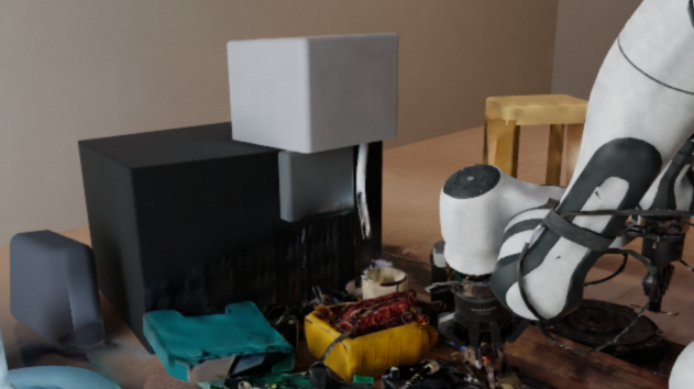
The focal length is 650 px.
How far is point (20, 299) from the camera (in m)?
1.543
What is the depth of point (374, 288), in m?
1.416
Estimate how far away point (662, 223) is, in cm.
133.5
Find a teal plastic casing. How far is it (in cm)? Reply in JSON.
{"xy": [208, 358], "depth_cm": 116.8}
